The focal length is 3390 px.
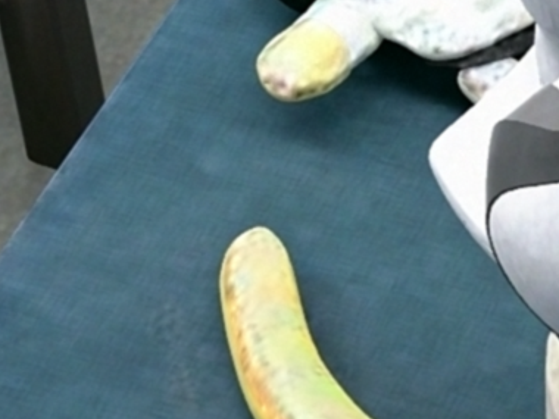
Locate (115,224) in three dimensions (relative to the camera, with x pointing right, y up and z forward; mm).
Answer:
(-75, -7, 1567)

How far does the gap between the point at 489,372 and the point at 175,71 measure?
0.814 ft

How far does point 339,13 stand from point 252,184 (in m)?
0.089

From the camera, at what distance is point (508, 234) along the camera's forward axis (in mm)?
1049

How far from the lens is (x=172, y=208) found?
1.570m

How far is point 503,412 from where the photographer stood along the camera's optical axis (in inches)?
57.74

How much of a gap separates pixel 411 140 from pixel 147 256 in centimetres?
13.7

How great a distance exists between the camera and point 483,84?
1.558 meters

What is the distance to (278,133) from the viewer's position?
159.7 centimetres

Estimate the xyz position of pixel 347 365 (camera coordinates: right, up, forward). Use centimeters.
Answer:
(3.0, -6.9, 149.4)

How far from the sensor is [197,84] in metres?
1.625

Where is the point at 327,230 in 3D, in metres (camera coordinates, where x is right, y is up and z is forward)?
(0.022, -0.009, 1.551)

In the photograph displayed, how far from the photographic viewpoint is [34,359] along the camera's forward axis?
1514 mm

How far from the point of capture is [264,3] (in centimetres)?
166.0

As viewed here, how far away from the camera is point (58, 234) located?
5.137ft
